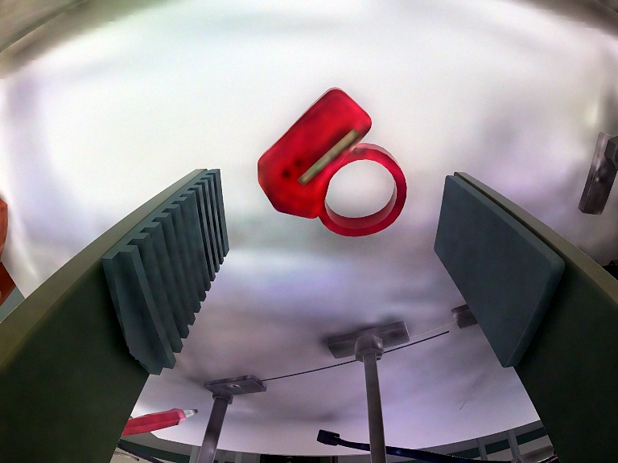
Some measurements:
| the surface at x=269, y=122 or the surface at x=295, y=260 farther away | The surface at x=295, y=260 |
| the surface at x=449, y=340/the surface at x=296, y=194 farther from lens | The surface at x=449, y=340 |
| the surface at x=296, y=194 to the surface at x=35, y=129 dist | 10.8 centimeters |
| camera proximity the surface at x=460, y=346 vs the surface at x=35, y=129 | The surface at x=35, y=129 |
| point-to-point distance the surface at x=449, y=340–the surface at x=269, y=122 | 13.3 centimeters |
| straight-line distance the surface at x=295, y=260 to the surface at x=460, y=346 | 10.5 centimeters |
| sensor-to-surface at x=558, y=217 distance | 9.9 centimeters |
